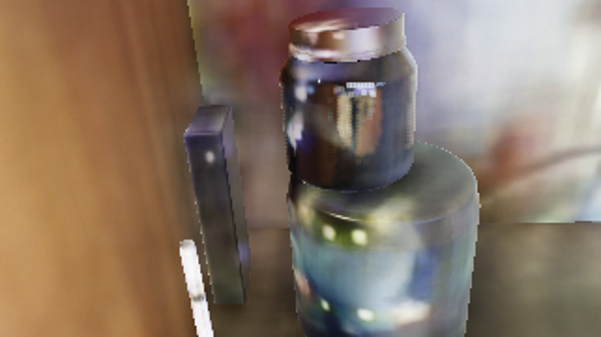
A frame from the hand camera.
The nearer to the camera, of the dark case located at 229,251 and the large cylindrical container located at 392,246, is the large cylindrical container.
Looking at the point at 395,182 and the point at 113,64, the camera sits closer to the point at 113,64.
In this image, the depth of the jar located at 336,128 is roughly 22 cm.
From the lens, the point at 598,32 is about 32 cm away.
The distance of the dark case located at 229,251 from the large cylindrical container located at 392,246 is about 11 cm.
